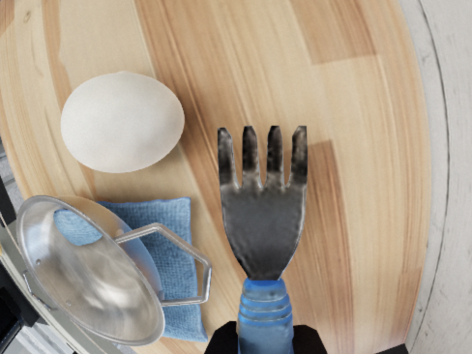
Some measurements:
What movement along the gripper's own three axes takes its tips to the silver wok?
9.6cm to the left; 0.1cm up; 2.8cm forward.

